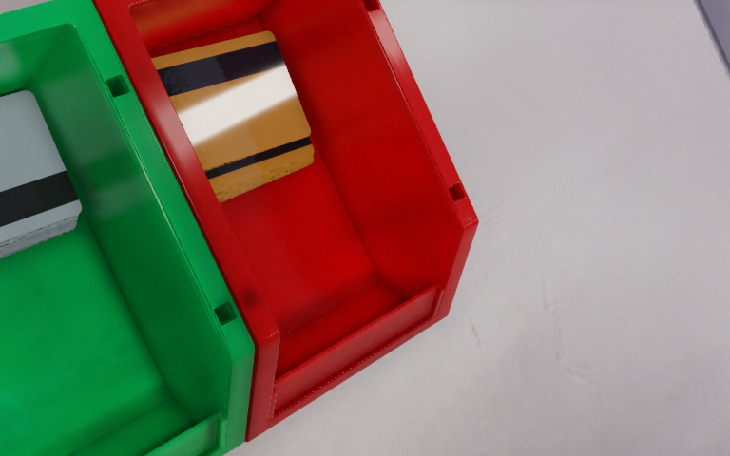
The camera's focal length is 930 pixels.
sensor-to-surface at (698, 104) distance:
62.9 centimetres
sensor-to-surface at (402, 173) distance:
41.5 centimetres
sensor-to-surface at (404, 406) distance:
46.0 centimetres
sensor-to-surface at (229, 101) distance:
42.5 centimetres
sensor-to-surface at (637, 279) distance:
56.6 centimetres
sensor-to-surface at (235, 37) distance:
44.4 centimetres
the surface at (698, 104) to the surface at (235, 37) dist:
34.3 centimetres
estimated depth of the surface at (143, 260):
35.9 centimetres
